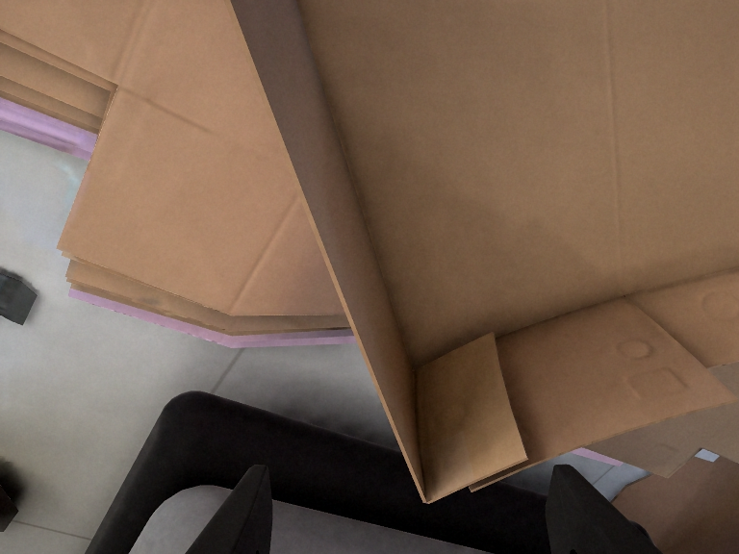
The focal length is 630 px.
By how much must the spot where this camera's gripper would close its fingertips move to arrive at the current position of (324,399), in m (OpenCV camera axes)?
(-0.046, 0.064, 0.419)

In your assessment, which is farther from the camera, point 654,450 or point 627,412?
point 654,450

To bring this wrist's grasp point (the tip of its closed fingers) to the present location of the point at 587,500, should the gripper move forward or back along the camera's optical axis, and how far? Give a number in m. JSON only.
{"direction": "back", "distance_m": 0.018}

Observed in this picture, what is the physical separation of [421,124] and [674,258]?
0.193 meters

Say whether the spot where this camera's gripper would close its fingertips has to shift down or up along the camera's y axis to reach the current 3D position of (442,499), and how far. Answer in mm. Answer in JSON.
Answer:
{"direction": "down", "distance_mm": 132}

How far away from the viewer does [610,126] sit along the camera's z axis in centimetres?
34.8

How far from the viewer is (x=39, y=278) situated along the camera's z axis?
1.450ft

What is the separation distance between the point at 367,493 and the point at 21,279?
11.31 inches

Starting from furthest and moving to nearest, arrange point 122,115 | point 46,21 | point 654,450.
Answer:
point 654,450 > point 122,115 > point 46,21

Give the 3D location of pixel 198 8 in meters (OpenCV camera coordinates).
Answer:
(-0.078, -0.122, 0.288)

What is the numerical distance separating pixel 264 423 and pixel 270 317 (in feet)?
0.314

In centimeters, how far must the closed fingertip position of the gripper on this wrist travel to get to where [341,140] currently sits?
22.1

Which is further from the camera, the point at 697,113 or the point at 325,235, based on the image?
the point at 697,113

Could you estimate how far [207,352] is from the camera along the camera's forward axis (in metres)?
0.498

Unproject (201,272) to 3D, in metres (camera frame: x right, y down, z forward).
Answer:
(-0.096, -0.002, 0.362)

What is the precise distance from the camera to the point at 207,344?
49.4cm

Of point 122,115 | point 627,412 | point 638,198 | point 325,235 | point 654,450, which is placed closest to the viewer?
point 325,235

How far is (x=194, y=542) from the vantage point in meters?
0.095

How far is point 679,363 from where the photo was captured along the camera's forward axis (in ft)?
1.161

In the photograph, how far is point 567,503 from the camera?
0.113 m

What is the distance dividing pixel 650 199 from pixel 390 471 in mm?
269

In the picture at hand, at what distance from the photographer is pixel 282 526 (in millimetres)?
399

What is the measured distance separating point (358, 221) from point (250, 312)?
0.101 metres

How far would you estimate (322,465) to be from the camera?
453 mm

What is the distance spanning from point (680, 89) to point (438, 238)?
152 millimetres

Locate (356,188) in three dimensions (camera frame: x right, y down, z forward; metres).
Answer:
(-0.007, -0.046, 0.331)
